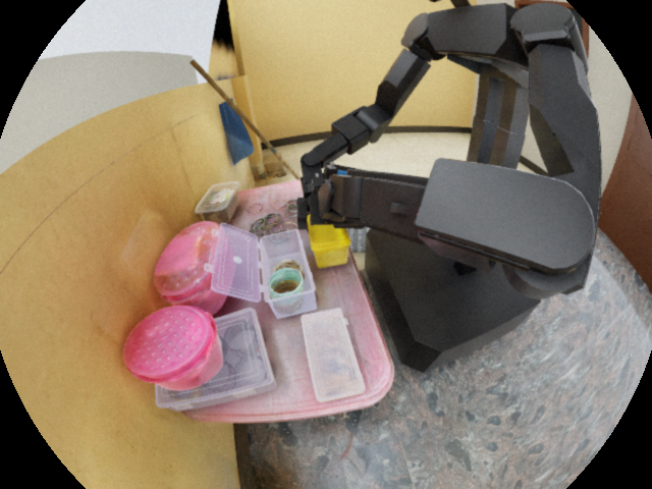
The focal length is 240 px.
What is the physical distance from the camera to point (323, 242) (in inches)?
20.08

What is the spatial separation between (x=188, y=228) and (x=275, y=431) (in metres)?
0.700

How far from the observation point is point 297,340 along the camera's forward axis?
423mm

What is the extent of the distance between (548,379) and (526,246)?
1.047 meters

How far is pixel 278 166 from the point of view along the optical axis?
190.0 centimetres

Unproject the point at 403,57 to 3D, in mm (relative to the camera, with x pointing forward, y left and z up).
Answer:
(495, -220, 528)

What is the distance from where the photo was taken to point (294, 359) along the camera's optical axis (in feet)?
1.292

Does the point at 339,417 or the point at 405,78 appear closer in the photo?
the point at 405,78

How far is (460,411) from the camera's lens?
586 millimetres

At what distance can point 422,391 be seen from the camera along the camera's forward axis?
0.672 metres

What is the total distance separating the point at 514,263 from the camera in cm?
14.4

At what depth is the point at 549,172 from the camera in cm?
19.1

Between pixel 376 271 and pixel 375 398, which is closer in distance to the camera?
pixel 375 398

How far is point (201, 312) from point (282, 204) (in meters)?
0.531

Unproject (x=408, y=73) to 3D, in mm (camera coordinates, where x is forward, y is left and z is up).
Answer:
(518, -232, 483)

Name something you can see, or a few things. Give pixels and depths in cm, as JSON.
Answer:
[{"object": "yellow tub", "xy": [335, 260], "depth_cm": 54.8}, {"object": "flat clear box", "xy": [327, 336], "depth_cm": 39.0}, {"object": "pink container", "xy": [185, 383], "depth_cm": 27.0}, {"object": "wooden stick", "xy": [217, 87], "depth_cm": 89.8}, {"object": "closed clear bangle box", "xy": [250, 350], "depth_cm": 35.2}, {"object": "open translucent box", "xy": [233, 247], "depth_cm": 48.2}]

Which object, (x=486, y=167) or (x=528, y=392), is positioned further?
(x=528, y=392)

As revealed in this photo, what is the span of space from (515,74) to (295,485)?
1.242 meters
